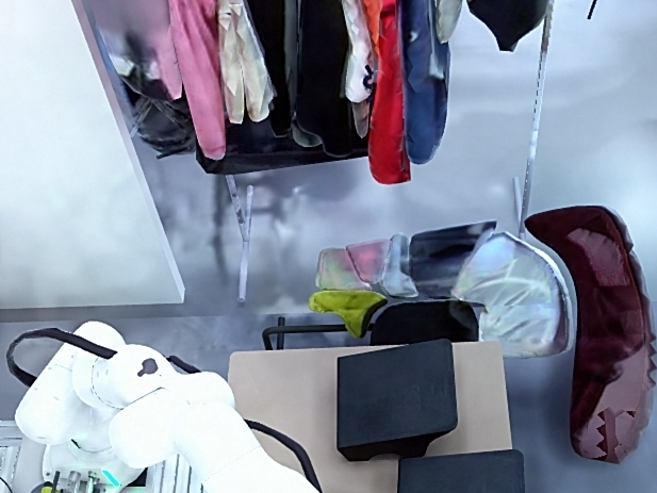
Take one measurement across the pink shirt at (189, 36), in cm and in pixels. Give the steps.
True span ≈ 10.6 cm
Opposite edges: (173, 38), (216, 34)
Apparent span = √((216 − 173)² + (38 − 34)²) = 43 px
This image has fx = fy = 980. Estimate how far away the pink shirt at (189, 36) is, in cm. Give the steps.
Depth = focal length × true span / apparent span = 980 × 10.6 / 43 = 241.6 cm
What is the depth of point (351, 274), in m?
2.81
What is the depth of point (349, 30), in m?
2.31
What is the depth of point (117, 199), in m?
2.88
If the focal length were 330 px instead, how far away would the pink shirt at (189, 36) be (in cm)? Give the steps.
Depth = focal length × true span / apparent span = 330 × 10.6 / 43 = 81.3 cm
